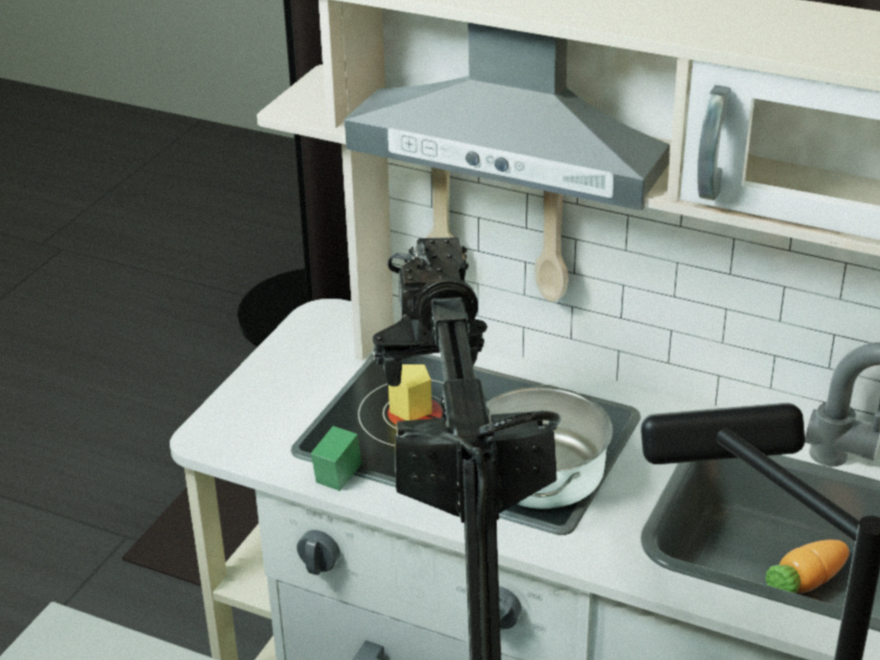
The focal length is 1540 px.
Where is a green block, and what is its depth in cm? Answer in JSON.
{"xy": [331, 455], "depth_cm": 133.9}
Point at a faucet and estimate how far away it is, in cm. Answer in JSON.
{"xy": [874, 351], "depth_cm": 128.8}
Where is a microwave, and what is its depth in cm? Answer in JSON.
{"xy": [830, 174], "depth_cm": 117.8}
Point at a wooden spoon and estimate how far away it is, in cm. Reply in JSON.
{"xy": [549, 272], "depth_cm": 142.8}
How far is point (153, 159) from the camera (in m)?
3.059
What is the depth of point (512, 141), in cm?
127.1
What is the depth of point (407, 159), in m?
1.318
